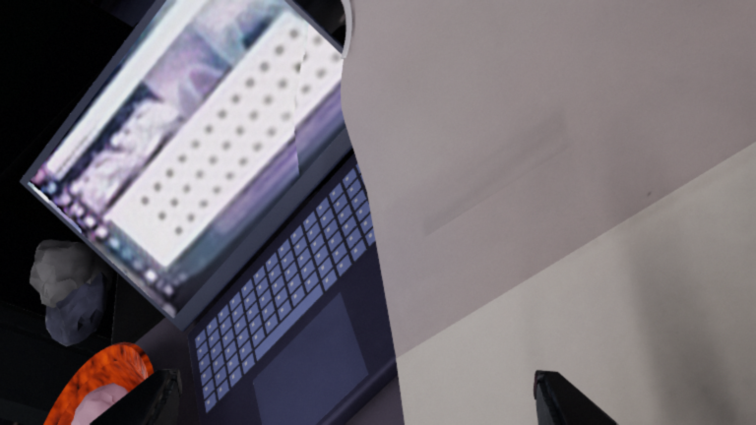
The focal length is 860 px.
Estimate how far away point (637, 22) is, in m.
0.402
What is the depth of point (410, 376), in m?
0.412
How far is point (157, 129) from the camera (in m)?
0.825
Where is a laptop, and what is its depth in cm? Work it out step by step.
Location: (211, 109)
Opposite edges: (115, 53), (291, 214)
Size in the image = √((291 − 115)² + (214 − 53)²) = 239 px
Physical size ≈ 22.4 cm
Depth = focal length × physical size / size in the image = 860 × 22.4 / 239 = 80.6 cm
